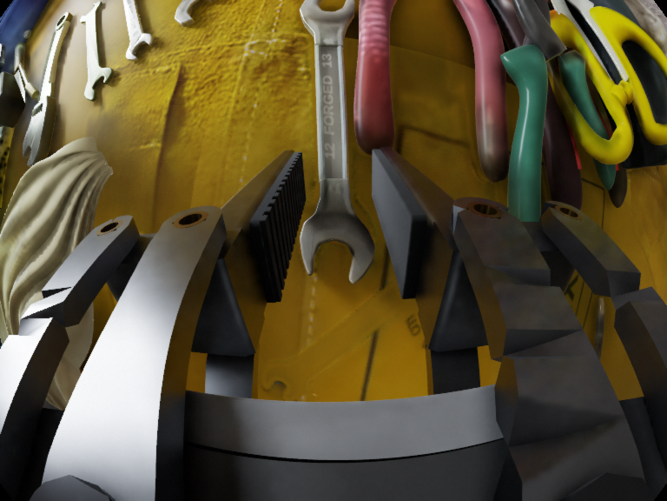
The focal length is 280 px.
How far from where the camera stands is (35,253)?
3.51 inches

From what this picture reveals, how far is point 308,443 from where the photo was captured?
1.7 centimetres

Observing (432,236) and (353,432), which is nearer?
(353,432)

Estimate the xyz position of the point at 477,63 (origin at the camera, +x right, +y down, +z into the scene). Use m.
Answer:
(0.069, -0.089, 0.101)

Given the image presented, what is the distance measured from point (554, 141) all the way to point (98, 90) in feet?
0.853

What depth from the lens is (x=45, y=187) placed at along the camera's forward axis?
8.4cm

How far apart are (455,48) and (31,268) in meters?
0.250

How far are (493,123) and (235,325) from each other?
0.121 meters

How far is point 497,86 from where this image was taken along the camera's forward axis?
0.096 metres

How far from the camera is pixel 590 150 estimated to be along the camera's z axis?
0.280ft

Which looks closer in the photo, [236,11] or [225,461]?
[225,461]

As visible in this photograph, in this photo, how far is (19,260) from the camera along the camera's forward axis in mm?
87

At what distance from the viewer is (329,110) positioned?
0.108 m

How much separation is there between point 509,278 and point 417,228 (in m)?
0.026

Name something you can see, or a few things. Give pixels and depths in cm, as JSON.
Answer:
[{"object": "yellow handled scissors", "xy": [589, 136], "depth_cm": 8.2}, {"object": "pink handled pliers", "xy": [495, 74], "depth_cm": 9.5}, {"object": "silver adjustable wrench", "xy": [38, 136], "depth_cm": 10.4}, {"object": "small open end wrench", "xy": [93, 80], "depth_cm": 10.8}, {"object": "large silver open-end wrench", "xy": [333, 150], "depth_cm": 11.0}, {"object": "green-handled pliers", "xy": [526, 151], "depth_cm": 8.8}]

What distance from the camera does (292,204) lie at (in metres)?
0.080

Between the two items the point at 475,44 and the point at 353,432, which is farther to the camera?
the point at 475,44

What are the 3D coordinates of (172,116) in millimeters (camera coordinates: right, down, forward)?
(-81, -67, 114)
